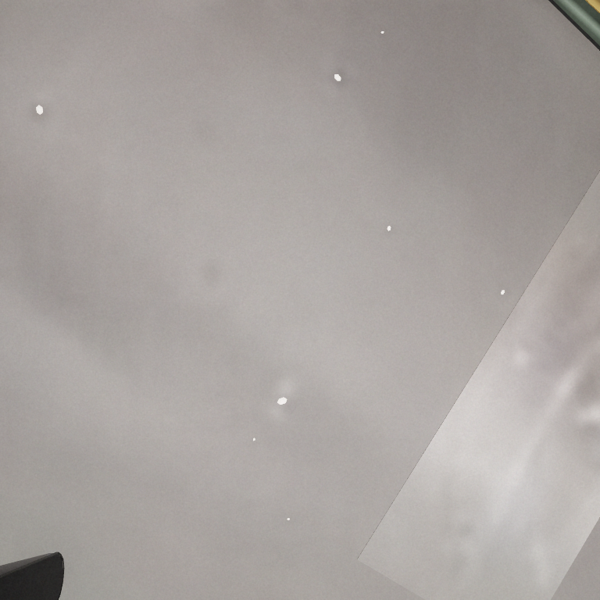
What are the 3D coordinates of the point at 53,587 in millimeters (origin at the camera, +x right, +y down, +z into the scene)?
(-38, 45, 107)

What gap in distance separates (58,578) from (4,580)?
0.071ft

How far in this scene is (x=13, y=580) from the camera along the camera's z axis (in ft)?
0.30

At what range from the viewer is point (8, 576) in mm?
91

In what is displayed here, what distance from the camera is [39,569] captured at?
0.10 metres

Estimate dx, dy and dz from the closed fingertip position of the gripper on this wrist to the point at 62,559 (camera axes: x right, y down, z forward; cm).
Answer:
(-4.4, -0.2, -0.7)

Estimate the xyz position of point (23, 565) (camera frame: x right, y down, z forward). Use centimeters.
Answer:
(-3.9, 3.7, 9.7)

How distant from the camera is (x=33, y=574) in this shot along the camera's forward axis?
9.9 cm

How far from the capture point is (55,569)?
0.355 feet

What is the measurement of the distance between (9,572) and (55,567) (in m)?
0.02

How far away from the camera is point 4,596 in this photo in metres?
0.09

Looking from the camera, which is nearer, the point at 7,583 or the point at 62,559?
the point at 7,583

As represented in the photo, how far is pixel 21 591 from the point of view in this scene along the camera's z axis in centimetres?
9.5

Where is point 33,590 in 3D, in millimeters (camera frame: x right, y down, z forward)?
(-38, 42, 99)

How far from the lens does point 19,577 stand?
94 mm

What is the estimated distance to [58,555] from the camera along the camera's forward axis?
4.32 inches

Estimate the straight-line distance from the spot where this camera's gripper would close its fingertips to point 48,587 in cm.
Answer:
4.6
